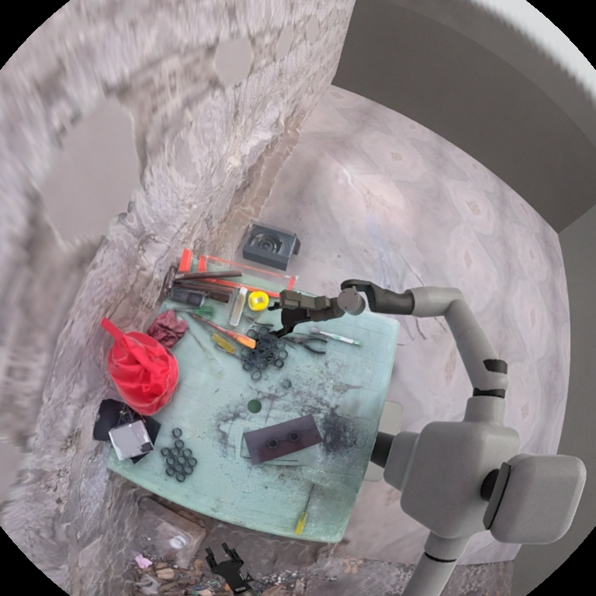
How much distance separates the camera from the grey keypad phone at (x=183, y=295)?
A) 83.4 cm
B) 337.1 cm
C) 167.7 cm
A)
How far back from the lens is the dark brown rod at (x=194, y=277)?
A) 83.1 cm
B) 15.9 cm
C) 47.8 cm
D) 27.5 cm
A)
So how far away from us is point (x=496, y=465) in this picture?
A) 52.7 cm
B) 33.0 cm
B)
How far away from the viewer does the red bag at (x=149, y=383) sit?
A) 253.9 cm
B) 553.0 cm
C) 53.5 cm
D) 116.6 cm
C)
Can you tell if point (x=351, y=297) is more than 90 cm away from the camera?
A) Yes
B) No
B)
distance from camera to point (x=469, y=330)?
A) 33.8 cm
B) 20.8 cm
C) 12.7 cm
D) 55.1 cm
D)
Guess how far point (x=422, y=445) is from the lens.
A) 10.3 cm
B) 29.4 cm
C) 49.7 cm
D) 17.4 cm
C)
